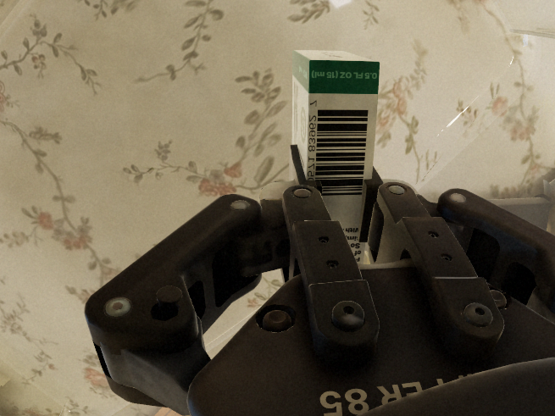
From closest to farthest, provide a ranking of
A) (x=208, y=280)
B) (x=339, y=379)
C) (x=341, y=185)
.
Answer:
(x=339, y=379) < (x=208, y=280) < (x=341, y=185)

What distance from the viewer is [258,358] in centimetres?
7.6

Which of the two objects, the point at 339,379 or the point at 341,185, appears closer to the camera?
the point at 339,379

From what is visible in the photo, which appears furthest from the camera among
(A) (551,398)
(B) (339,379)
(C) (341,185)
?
(C) (341,185)

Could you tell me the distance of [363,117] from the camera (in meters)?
0.130

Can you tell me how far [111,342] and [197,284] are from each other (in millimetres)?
30

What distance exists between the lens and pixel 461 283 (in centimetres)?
8.3

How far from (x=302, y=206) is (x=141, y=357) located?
0.193ft

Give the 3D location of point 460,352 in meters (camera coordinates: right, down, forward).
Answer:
(0.034, 0.027, 0.074)

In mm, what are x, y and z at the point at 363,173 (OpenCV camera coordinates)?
(28, -11, 138)

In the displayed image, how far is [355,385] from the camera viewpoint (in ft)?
0.232

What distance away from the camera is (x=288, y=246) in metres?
0.124

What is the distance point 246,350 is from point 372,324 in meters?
0.024

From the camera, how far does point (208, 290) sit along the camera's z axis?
10.8 cm

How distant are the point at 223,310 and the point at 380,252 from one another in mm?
48

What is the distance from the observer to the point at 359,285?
0.082 meters

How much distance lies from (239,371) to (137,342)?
0.071 feet

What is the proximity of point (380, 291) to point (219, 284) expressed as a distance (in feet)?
0.164

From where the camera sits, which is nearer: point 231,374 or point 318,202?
point 231,374

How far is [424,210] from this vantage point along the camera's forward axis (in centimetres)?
11.7

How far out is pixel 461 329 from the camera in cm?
7.3

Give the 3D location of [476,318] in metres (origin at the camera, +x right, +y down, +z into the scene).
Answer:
(0.037, 0.021, 0.074)

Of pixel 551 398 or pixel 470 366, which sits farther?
pixel 470 366
